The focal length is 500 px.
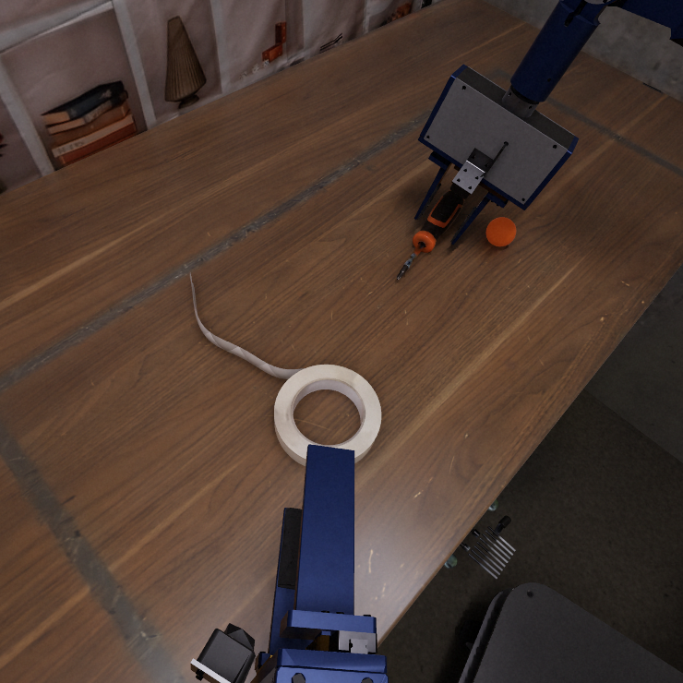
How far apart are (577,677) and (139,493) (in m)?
0.860

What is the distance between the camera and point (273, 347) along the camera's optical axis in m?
0.603

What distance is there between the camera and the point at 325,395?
57.6 centimetres

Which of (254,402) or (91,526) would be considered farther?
(254,402)

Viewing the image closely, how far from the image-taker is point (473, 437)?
566mm

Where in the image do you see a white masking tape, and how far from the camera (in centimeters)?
[284, 406], 53.7 centimeters

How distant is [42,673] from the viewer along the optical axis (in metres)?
0.416

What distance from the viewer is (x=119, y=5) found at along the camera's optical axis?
63.6cm

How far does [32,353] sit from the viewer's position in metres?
0.568

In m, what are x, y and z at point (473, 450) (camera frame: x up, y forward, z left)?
(-0.122, 0.558, -0.148)

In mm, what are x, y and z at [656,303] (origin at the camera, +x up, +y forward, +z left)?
(99, 1289, -816)

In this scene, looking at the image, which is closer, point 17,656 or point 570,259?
point 17,656

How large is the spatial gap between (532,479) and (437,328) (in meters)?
1.014

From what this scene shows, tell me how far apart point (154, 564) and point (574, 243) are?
697mm

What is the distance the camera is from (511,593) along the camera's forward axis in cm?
95.3

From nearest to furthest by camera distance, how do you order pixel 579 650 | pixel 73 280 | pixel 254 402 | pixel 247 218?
pixel 254 402, pixel 73 280, pixel 247 218, pixel 579 650

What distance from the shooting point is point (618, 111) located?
956 mm

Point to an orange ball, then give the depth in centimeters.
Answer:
(505, 233), 69.8 centimeters

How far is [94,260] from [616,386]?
58.74 inches
